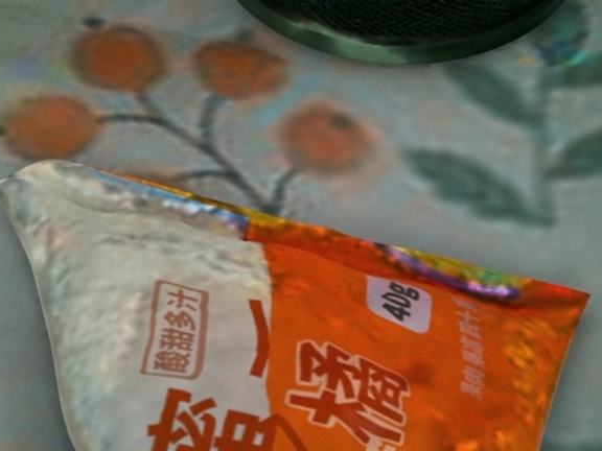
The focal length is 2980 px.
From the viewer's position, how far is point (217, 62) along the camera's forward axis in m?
0.65

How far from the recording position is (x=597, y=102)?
64.0 cm

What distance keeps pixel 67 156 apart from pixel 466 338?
107 millimetres

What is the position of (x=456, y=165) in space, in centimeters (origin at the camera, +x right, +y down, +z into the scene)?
(3.3, -1.3, 62.6)

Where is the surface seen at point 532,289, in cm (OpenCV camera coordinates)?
(4.5, 1.3, 58.4)

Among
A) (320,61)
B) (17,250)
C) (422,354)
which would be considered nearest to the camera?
(422,354)

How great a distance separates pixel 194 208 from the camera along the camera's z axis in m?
0.59

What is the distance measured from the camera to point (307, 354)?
0.55 meters

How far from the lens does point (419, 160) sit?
2.056 feet

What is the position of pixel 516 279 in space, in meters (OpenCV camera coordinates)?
(0.042, 0.011, 0.585)

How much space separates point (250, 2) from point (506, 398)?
0.13 meters

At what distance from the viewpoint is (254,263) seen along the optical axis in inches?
22.46

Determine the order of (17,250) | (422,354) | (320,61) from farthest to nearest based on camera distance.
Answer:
(320,61) > (17,250) > (422,354)

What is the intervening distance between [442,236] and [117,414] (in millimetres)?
98

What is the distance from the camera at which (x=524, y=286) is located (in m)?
0.58

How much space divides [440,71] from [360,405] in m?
0.12

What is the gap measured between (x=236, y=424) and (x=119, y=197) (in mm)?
71

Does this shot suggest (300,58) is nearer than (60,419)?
No

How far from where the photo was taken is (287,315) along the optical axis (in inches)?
21.97

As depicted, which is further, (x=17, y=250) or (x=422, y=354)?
(x=17, y=250)

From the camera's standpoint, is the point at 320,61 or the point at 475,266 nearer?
the point at 475,266

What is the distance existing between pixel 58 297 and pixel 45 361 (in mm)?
22

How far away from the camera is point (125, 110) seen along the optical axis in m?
0.64
